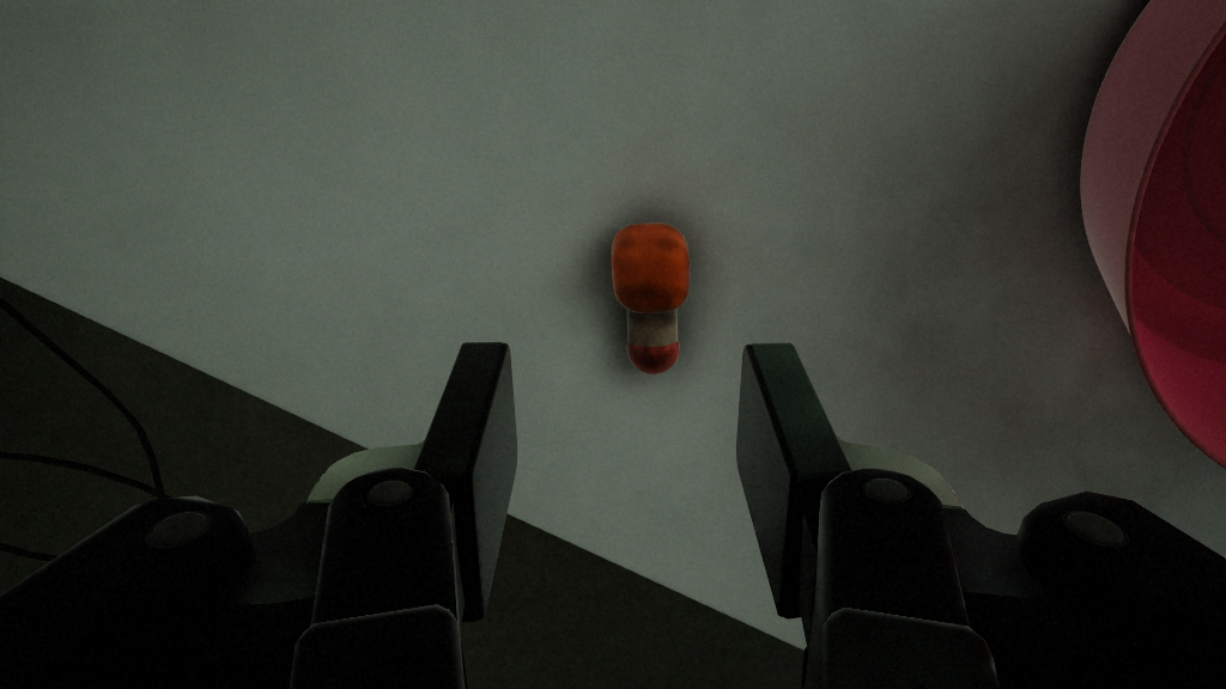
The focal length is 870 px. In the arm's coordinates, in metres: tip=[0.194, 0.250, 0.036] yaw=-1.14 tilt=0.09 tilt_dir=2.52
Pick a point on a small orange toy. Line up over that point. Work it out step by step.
Small orange toy: pixel (639, 247)
Where the gripper would land: (645, 263)
Gap right in the picture ≈ -0.002 m
Gap up in the picture ≈ 0.003 m
Picture right, in the arm's axes = (cos(yaw), sin(yaw)) = (cos(-1.14), sin(-1.14)) = (0.418, -0.909)
Picture up, in the arm's axes = (-sin(yaw), cos(yaw)) = (0.909, 0.418)
Move = gap right × picture right + gap up × picture up = -0.002 × (0.418, -0.909) + 0.003 × (0.909, 0.418) = (0.002, 0.003) m
Target = tip + move = (0.194, 0.250) + (0.002, 0.003) = (0.196, 0.253) m
Distance to move = √(0.002² + 0.003²) = 0.004 m
Lined up already (within 0.02 m)? 0.004 < 0.02, so yes
